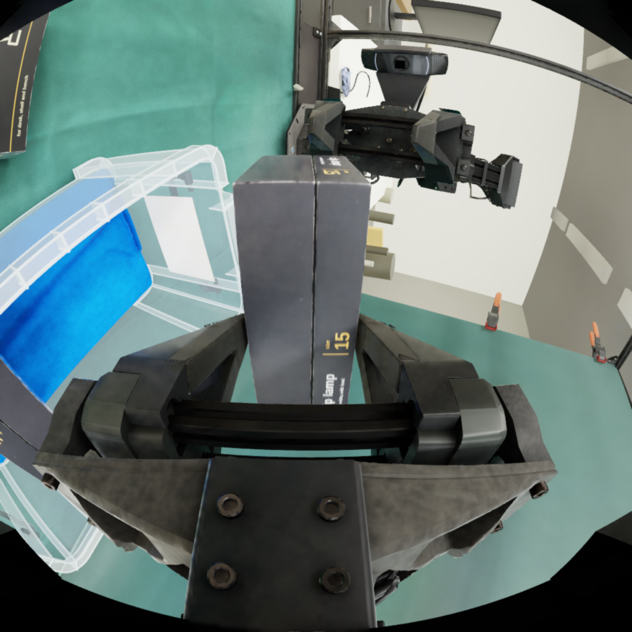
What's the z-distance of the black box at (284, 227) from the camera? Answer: about 12.0 cm
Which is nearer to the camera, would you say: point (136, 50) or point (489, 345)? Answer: point (136, 50)
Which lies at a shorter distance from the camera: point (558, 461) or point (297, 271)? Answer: point (297, 271)
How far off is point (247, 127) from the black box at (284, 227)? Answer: about 46.1 cm
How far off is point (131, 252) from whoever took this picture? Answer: about 31.3 cm
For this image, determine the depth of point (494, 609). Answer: about 1.8 cm
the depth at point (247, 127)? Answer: about 47.1 cm
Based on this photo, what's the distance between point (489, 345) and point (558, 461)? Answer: about 35.9 cm
